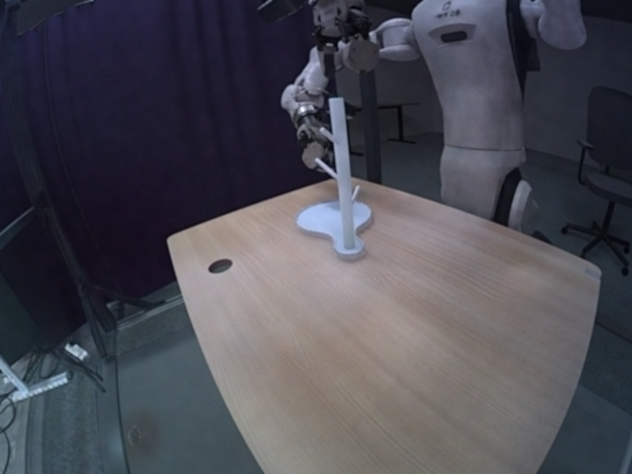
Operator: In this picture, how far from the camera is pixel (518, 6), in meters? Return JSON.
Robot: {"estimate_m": 0.315}
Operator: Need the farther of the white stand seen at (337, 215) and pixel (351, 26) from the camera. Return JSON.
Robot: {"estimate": "white stand seen at (337, 215)"}
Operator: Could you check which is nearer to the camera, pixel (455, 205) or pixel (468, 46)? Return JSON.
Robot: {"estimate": "pixel (468, 46)"}
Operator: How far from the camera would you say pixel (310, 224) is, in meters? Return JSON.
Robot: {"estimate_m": 0.580}
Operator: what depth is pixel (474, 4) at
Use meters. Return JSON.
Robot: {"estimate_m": 0.350}
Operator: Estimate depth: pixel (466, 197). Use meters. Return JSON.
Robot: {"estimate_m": 0.588}
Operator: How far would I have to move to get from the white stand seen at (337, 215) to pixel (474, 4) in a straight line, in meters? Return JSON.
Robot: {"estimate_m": 0.579}
